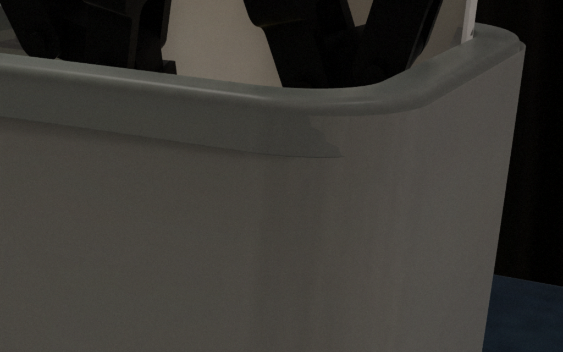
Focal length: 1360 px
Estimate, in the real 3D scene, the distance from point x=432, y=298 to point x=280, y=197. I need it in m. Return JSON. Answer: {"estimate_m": 0.06}
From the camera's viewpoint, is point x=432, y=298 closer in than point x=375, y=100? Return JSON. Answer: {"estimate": false}
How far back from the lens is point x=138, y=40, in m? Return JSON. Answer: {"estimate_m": 0.35}
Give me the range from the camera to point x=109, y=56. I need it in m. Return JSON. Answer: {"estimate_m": 0.34}
